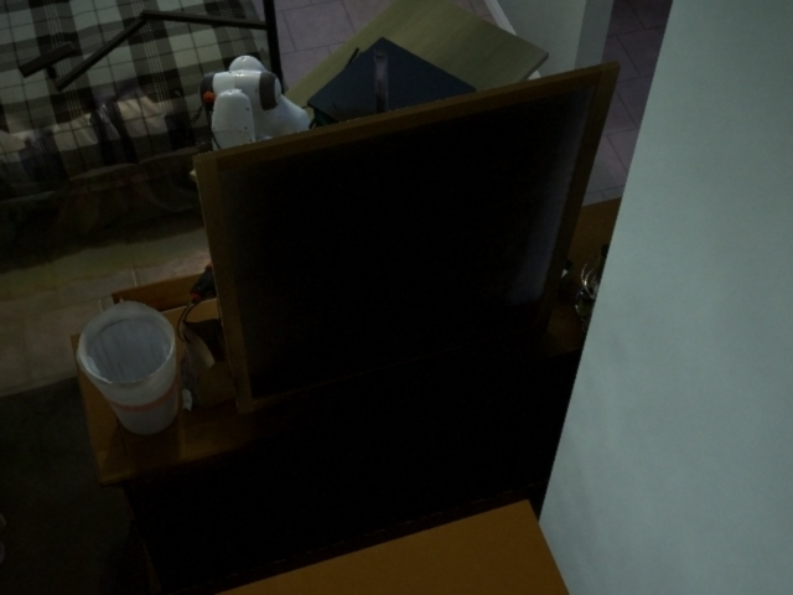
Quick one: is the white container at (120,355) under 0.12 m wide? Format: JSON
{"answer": false}
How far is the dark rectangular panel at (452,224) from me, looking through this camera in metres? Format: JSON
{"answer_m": 2.72}
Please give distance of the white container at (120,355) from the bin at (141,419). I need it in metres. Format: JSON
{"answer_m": 0.18}
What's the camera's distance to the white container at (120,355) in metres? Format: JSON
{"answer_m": 3.04}
